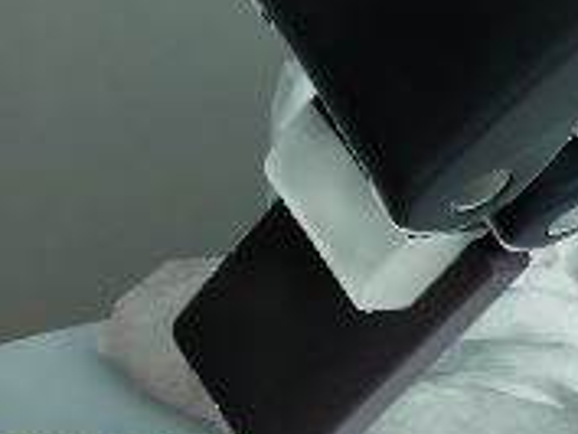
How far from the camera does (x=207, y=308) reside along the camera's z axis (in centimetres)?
19.9

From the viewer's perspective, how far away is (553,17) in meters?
0.141

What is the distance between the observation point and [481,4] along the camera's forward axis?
0.473 feet

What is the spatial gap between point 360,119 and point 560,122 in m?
0.015

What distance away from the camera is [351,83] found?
0.151m

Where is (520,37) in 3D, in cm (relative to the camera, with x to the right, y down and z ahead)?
(1.6, -1.3, 14.2)

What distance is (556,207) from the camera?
16.6 cm

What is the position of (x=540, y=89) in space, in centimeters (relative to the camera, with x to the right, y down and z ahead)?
(1.8, -0.9, 14.3)

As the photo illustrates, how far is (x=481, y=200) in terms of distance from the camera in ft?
0.503

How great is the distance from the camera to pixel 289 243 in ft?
0.628

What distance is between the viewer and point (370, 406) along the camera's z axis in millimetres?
188

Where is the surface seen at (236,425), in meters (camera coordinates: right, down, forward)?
(-0.005, 0.021, 0.198)

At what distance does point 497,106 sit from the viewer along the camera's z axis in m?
0.143
